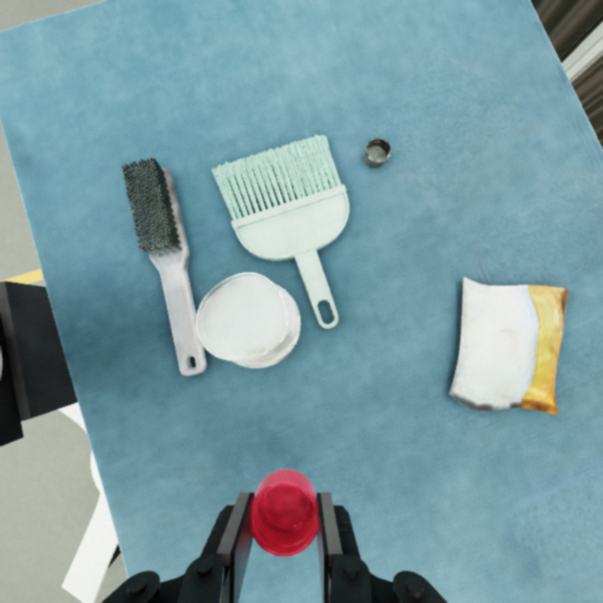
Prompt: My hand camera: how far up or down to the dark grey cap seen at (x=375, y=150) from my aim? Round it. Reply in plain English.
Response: About 27 cm up.

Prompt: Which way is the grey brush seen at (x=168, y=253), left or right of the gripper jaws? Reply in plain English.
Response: Left, I think.

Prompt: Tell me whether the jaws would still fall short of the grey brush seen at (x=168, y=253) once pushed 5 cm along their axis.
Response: Yes

